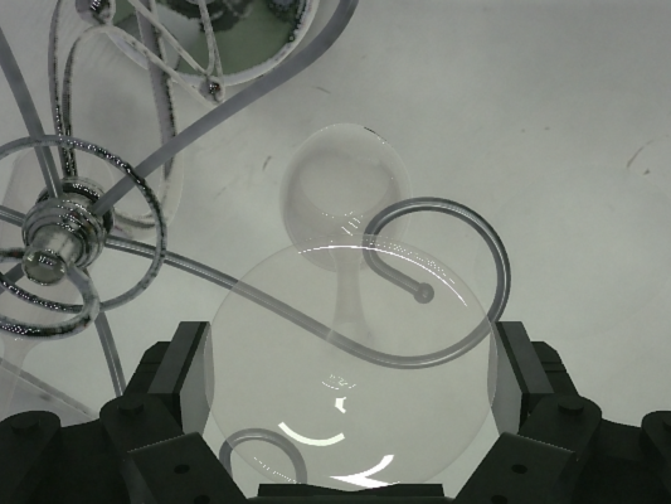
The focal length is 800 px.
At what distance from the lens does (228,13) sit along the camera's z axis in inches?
19.54

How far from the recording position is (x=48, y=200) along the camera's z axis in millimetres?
223

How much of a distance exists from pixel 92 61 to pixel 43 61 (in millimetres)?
33

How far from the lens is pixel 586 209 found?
0.600 m

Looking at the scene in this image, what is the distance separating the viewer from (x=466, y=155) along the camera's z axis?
57.6cm

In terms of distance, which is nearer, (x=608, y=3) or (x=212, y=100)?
(x=212, y=100)

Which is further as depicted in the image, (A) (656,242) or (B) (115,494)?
(A) (656,242)

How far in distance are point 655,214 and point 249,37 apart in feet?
1.091

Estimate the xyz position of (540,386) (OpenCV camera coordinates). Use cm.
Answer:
(4.2, 2.7, 16.2)

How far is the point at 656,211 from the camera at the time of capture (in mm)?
601

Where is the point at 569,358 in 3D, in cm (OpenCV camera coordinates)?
(20.1, 9.1, 67.9)

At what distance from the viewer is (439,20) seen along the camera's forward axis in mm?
523

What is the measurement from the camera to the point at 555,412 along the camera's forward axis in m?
0.151

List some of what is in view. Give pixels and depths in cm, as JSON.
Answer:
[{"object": "wine glass rack", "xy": [197, 33], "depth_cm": 50.3}, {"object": "clear wine glass", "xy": [407, 391], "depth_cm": 19.0}]

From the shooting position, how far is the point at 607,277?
0.634 metres

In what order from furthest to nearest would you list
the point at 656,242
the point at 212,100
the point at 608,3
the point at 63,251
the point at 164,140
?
the point at 656,242 → the point at 608,3 → the point at 212,100 → the point at 164,140 → the point at 63,251

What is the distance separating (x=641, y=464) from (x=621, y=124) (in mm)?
463

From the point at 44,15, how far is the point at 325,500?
475 millimetres
